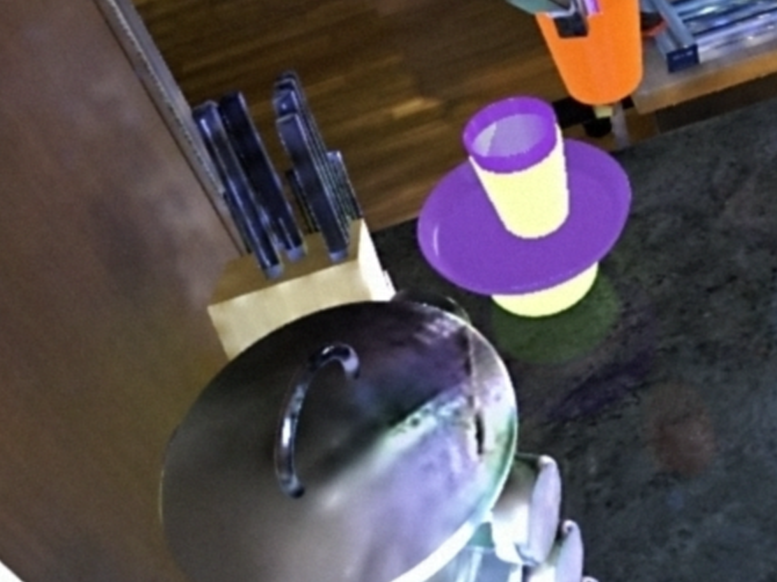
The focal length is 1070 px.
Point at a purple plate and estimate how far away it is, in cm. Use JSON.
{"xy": [452, 236], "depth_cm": 94.2}
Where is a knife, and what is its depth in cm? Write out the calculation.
Pixel: (259, 245)
Endpoints: (200, 105), (275, 277)
Apparent span = sqrt((275 - 200)^2 + (277 - 105)^2) = 188 px
Real span ≈ 12.8 cm
Distance = focal length * real span / apparent span = 1070 * 12.8 / 188 = 72.9 cm
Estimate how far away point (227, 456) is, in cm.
47.7
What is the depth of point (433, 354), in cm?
49.3
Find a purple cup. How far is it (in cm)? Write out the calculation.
Pixel: (515, 130)
Endpoints: (471, 156), (553, 115)
Apparent span = sqrt((553 - 471)^2 + (156 - 115)^2) = 92 px
Real span ≈ 7.7 cm
Distance = focal length * real span / apparent span = 1070 * 7.7 / 92 = 89.6 cm
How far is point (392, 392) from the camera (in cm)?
47.8
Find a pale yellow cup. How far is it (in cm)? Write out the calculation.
Pixel: (521, 197)
Endpoints: (492, 201), (565, 174)
Apparent span = sqrt((565 - 492)^2 + (201 - 174)^2) = 78 px
Real span ≈ 6.5 cm
Distance = focal length * real span / apparent span = 1070 * 6.5 / 78 = 89.2 cm
